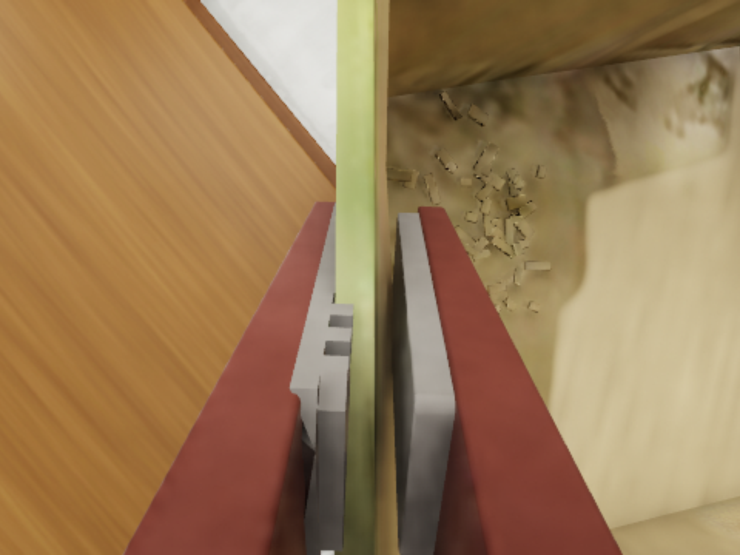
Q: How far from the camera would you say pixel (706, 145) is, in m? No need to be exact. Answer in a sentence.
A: From where the picture was taken, pixel (706, 145) is about 0.24 metres away.
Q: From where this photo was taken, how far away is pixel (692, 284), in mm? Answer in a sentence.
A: The z-distance from the camera to pixel (692, 284) is 237 millimetres.
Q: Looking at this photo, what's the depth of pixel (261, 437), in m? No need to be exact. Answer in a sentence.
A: Pixel (261, 437) sits 0.03 metres from the camera.
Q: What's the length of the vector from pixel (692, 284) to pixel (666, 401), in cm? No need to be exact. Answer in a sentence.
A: A straight line from pixel (692, 284) to pixel (666, 401) would be 6 centimetres long.
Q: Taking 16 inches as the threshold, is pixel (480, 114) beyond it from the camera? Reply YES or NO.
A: NO
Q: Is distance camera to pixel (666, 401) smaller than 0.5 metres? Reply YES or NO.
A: YES
